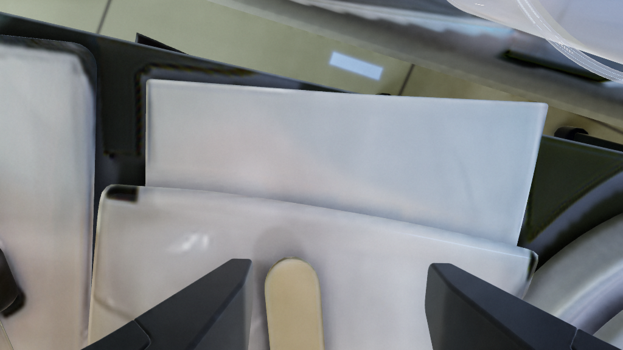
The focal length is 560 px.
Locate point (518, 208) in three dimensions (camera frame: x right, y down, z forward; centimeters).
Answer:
(5.9, 1.0, 15.8)

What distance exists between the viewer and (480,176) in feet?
0.510

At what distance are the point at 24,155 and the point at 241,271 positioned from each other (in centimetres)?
8.1

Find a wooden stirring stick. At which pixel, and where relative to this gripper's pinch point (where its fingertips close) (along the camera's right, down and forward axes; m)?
(288, 280), offset (-0.011, 0.004, 0.026)

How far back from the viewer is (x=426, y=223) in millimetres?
158

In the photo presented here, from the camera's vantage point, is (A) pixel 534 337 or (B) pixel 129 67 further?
(B) pixel 129 67

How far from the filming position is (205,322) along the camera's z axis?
74 mm

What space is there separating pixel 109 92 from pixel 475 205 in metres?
0.106

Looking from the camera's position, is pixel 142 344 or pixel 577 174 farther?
pixel 577 174

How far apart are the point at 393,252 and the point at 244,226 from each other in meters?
0.041

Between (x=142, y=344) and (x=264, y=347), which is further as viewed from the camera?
(x=264, y=347)

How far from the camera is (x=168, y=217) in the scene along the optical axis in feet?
0.476

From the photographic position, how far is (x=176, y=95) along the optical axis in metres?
0.148

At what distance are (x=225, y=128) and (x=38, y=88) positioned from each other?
48mm

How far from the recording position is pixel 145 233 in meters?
0.145

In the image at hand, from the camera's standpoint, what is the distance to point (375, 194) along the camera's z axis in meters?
0.156

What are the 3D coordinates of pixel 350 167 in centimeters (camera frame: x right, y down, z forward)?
(1.1, -0.2, 15.4)

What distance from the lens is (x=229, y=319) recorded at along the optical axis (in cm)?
8.4
